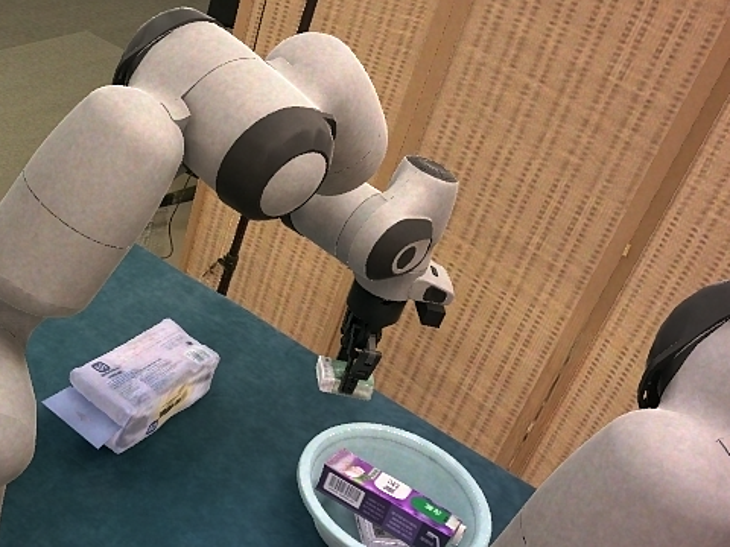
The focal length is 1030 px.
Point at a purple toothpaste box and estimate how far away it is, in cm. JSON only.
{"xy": [438, 531], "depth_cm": 126.7}
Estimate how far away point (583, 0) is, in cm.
184.6
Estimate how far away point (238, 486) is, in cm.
138.6
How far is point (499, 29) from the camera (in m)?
1.968
